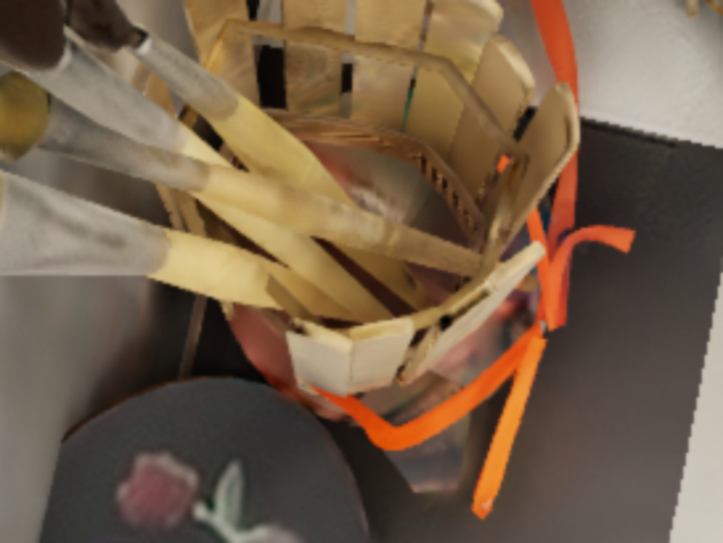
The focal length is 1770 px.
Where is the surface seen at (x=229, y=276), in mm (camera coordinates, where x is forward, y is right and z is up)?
(267, -19, -1)

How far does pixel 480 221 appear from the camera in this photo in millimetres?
345

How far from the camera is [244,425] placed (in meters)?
0.339

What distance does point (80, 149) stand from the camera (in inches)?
8.85

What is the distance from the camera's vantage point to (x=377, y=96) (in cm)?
32.5

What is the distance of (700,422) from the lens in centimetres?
36.6

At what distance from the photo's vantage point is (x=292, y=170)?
27.0cm

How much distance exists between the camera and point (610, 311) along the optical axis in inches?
14.48

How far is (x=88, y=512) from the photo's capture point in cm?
32.3

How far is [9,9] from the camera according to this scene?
7.76 inches
